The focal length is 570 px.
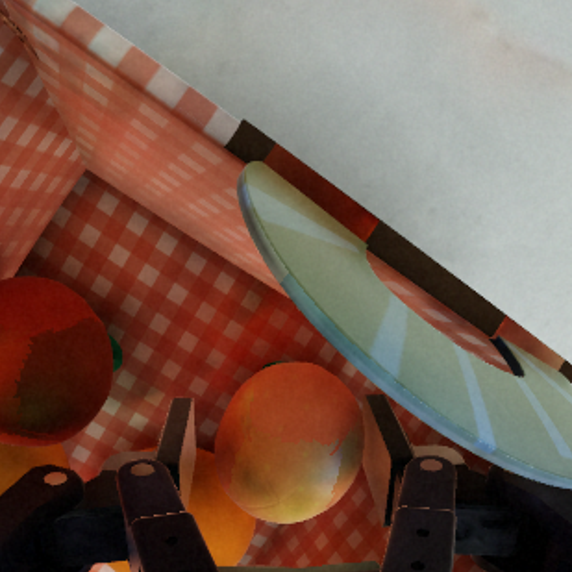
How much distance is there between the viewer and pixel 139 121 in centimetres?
8.9

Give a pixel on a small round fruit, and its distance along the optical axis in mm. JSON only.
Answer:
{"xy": [278, 441], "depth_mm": 144}

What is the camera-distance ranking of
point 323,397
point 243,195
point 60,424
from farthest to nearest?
point 323,397 > point 60,424 > point 243,195

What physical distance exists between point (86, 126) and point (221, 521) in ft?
0.401

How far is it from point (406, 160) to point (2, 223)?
0.130m

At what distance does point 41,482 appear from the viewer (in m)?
0.110

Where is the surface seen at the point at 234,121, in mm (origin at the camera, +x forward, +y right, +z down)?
(79, -7, -24)

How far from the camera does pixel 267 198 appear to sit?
0.223 feet

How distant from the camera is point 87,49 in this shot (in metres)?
0.071

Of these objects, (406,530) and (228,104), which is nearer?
(406,530)

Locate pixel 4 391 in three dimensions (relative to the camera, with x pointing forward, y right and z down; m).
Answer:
(0.120, -0.064, 0.026)

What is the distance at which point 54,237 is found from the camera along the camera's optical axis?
0.158 m

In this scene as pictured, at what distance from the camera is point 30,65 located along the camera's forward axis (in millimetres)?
90

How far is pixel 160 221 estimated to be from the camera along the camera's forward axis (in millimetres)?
164

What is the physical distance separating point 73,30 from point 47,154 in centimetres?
6.1

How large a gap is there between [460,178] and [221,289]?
94 mm

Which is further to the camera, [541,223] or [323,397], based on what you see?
[541,223]

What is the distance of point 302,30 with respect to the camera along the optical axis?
0.169 meters
